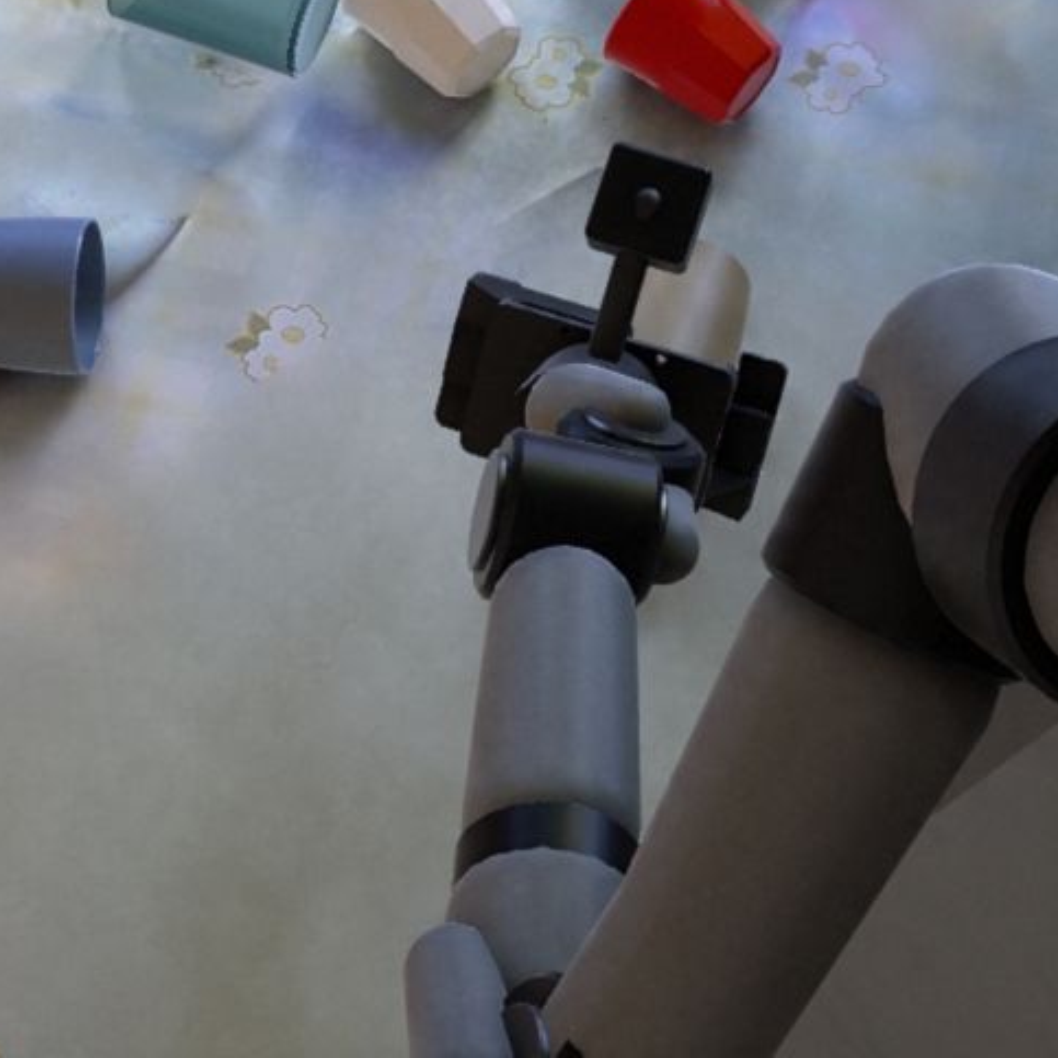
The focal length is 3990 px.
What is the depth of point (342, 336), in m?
1.81
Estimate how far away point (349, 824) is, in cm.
167.1
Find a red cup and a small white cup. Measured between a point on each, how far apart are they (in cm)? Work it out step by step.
Red cup: at (680, 9), depth ≈ 185.6 cm
Small white cup: at (423, 18), depth ≈ 185.4 cm
Difference in the image plane ≈ 11.9 cm
Depth difference = 185.6 - 185.4 = 0.2 cm
Total distance = sqrt(difference in the image plane^2 + depth difference^2) = sqrt(11.9^2 + 0.2^2) = 11.9 cm
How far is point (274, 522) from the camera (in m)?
1.75
